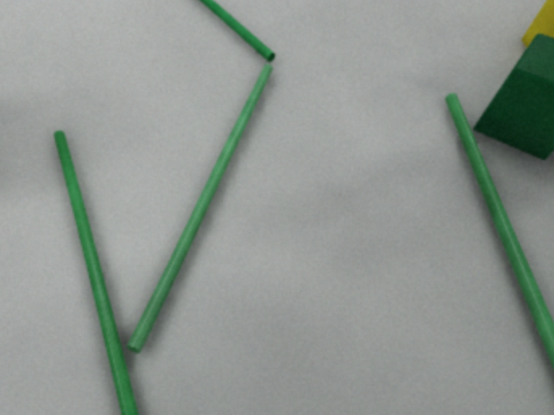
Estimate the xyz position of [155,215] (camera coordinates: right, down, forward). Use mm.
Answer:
(-77, 5, 271)

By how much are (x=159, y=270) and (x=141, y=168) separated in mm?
82

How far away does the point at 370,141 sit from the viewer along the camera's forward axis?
0.339 m

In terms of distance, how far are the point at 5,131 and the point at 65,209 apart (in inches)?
3.55

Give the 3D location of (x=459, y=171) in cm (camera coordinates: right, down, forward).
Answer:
(11.6, -2.0, 33.0)

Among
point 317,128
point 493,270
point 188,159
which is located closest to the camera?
point 493,270

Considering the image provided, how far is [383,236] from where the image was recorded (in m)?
0.286

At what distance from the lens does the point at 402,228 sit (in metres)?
0.292

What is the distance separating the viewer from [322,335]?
0.778 feet

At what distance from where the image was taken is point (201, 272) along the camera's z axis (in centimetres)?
25.0

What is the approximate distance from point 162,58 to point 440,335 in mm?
289

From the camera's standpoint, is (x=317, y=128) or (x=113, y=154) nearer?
(x=113, y=154)

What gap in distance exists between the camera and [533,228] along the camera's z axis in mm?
307

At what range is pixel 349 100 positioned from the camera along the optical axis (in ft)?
1.197

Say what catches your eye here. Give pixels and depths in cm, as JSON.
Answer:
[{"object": "green cube", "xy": [541, 107], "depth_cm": 32.7}]

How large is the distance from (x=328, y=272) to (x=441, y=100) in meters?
0.185

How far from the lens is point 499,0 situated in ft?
1.579

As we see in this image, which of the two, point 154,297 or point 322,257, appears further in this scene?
point 322,257
